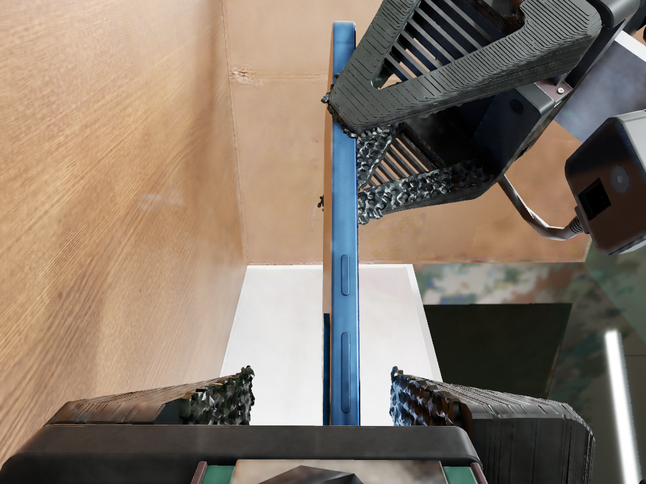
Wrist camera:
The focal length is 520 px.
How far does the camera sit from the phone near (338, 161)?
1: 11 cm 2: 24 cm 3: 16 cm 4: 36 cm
3
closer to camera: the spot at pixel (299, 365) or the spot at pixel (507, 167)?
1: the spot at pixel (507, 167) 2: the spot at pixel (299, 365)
1
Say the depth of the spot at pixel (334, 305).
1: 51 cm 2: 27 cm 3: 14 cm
3
